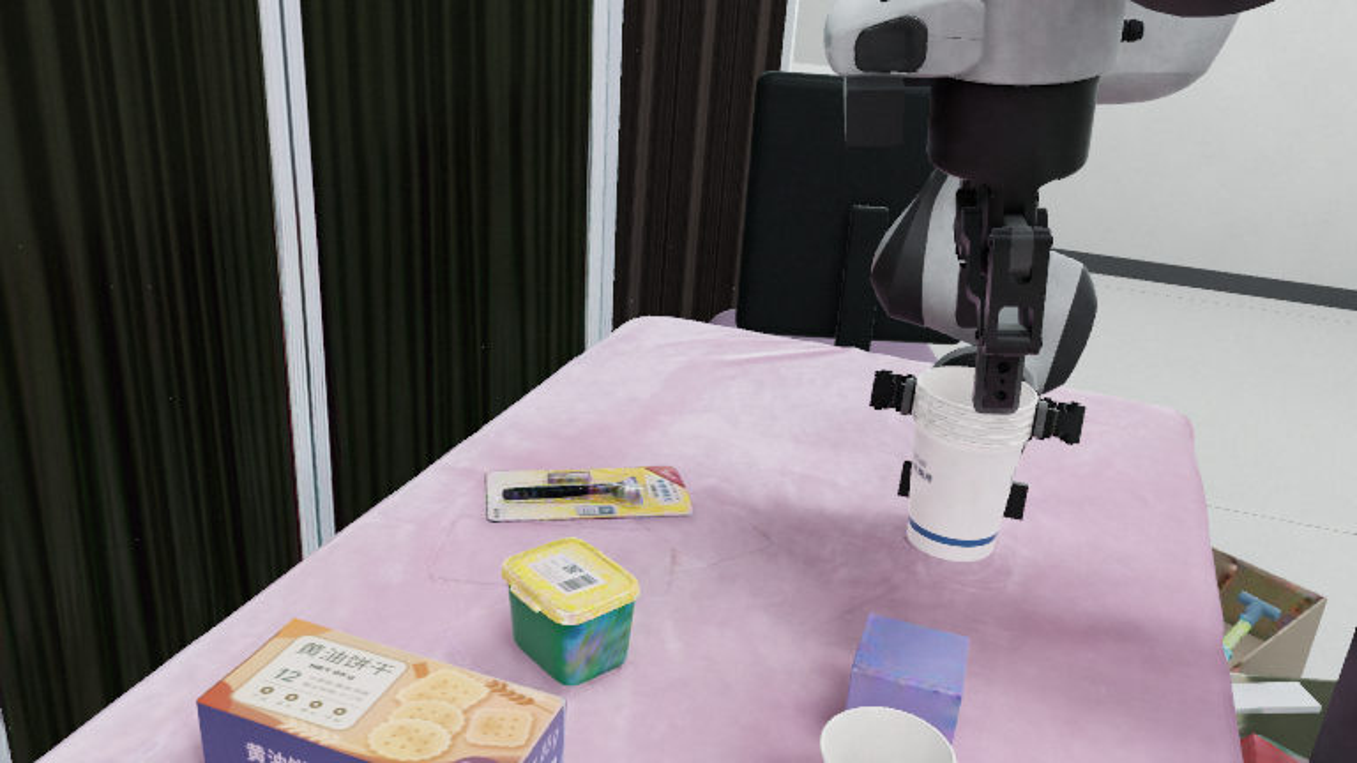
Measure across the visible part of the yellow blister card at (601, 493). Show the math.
Physical span ≈ 18.7 cm
Opposite edges: (485, 497), (687, 491)
Span in pixels = √((687 - 485)² + (497 - 491)²) = 202 px
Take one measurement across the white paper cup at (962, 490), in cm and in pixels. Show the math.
Physical span ≈ 5.8 cm
Opposite edges: (910, 481), (1006, 499)
Span in pixels = √((1006 - 910)² + (499 - 481)²) = 98 px
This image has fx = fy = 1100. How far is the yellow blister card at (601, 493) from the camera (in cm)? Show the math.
Distance = focal length × physical span / span in pixels = 1100 × 18.7 / 202 = 101.8 cm
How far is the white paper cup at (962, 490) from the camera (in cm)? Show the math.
Distance = focal length × physical span / span in pixels = 1100 × 5.8 / 98 = 65.1 cm
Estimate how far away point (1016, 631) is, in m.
0.86
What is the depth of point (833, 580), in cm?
91.4
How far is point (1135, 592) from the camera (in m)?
0.93
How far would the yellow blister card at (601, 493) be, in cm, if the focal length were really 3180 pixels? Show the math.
Distance = focal length × physical span / span in pixels = 3180 × 18.7 / 202 = 294.4 cm
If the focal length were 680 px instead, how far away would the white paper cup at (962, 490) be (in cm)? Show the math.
Distance = focal length × physical span / span in pixels = 680 × 5.8 / 98 = 40.2 cm
